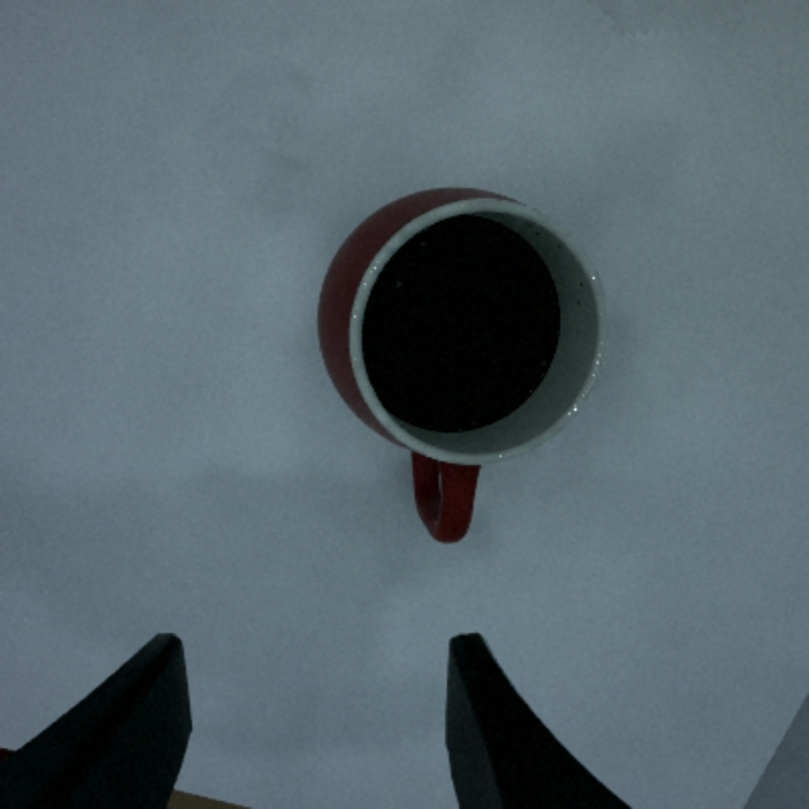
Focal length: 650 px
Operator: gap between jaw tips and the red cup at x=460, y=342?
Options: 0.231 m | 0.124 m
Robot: 0.124 m
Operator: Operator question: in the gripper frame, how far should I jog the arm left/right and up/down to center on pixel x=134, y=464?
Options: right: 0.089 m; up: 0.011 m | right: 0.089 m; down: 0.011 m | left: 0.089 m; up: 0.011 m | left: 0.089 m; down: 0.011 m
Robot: left: 0.089 m; down: 0.011 m
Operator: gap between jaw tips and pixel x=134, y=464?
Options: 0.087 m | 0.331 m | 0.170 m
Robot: 0.170 m
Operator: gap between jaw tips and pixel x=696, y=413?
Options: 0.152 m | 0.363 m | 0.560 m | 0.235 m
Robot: 0.235 m
